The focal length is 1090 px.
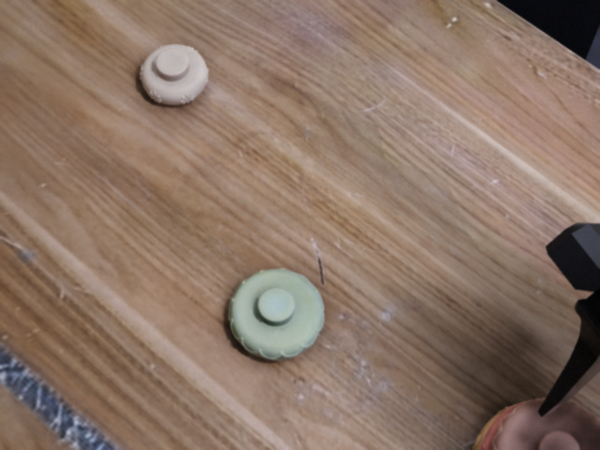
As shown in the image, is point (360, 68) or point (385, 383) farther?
point (360, 68)

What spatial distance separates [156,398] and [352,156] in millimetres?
236

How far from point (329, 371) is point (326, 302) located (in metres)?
0.052

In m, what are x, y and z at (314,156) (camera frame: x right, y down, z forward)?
(0.011, -0.052, 0.827)

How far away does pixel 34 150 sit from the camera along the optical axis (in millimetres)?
828

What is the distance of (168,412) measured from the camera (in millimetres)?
738

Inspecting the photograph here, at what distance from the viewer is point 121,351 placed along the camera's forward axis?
75.7cm

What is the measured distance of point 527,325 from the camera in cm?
76.6

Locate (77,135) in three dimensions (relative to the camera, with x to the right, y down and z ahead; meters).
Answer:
(-0.171, -0.069, 0.834)

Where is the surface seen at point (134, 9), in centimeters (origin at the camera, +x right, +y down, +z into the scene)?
(-13.5, -17.5, 88.7)

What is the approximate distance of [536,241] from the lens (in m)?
0.795

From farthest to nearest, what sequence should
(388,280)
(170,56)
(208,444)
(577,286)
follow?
(170,56)
(388,280)
(208,444)
(577,286)

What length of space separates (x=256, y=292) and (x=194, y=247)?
2.59 inches

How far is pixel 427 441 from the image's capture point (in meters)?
0.730

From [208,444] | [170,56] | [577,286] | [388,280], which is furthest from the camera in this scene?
[170,56]

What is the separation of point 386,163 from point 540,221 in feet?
0.400

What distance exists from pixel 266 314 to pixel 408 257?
0.118m

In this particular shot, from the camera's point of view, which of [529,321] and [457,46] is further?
[457,46]

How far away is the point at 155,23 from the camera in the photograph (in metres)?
0.881

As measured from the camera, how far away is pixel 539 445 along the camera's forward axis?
0.666 metres

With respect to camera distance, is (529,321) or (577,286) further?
(529,321)

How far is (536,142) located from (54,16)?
0.398 m

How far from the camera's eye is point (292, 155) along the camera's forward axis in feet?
2.713
